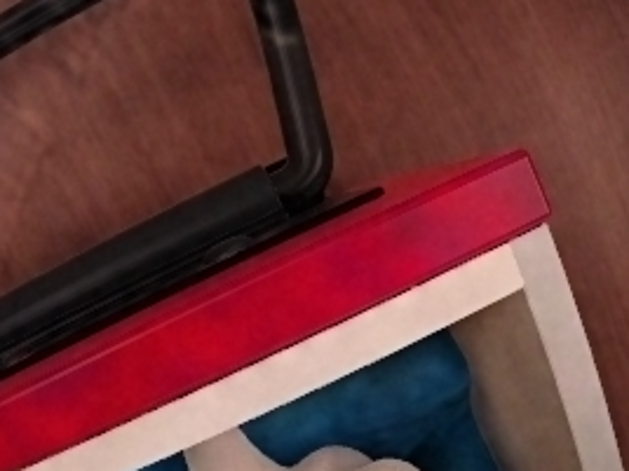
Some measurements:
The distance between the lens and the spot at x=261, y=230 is 9.8 centimeters.
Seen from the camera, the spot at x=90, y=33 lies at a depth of 14.2 centimeters.
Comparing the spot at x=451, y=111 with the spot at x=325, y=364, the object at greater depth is the spot at x=451, y=111.
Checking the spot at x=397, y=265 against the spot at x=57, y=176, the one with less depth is the spot at x=397, y=265.
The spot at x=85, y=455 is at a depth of 6.3 centimeters.
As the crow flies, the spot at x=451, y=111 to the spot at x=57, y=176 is 9.9 centimeters.
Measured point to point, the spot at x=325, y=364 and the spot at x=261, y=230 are 3.6 centimeters apart.
